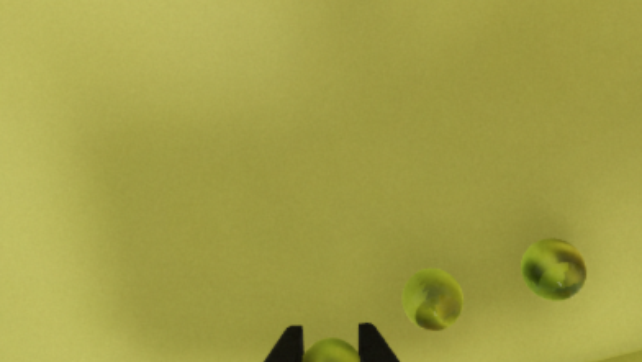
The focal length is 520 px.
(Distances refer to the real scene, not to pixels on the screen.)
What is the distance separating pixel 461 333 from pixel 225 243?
6.0cm

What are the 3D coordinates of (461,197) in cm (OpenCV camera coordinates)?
(3.0, 0.3, 10.9)

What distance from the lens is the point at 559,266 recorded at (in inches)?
4.01

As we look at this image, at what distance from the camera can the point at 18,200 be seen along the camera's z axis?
0.356ft

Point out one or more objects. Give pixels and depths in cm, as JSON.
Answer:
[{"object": "green marble", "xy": [551, 259], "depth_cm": 10.3}]

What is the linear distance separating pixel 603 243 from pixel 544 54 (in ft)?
0.16

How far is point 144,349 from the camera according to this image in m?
0.13

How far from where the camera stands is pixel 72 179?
4.19 inches

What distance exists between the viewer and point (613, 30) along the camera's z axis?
9.3 cm

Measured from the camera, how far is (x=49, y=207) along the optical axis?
0.11 metres

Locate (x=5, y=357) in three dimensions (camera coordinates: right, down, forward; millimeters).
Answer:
(-73, 41, 127)

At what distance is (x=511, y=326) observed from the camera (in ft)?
0.41

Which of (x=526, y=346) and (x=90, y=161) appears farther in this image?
(x=526, y=346)

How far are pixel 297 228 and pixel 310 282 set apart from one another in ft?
0.05

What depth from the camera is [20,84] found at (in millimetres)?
98

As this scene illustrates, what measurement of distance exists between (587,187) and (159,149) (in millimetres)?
89
